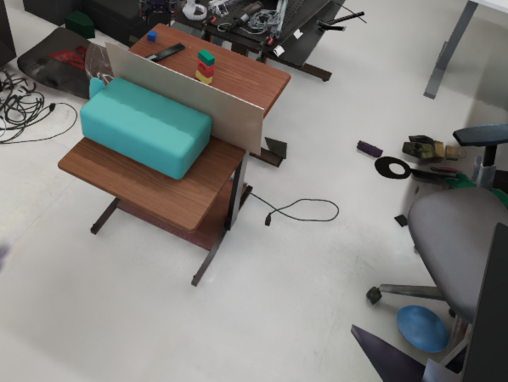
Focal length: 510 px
- Find the distance between the blue ball seen at (420, 334) and the thin upright board seen at (232, 128). Round it.
- My estimate is 1.1 m.
- Find the distance between the turquoise box seen at (138, 114) and the dark grey handheld controller seen at (251, 14). Round it.
- Best guess: 0.7 m.
- the depth at the dark grey bag seen at (68, 46)? Round it.
- The depth is 2.9 m.
- Would you say the turquoise box seen at (138, 114) is wider than 0.1 m? Answer yes or no.
- Yes
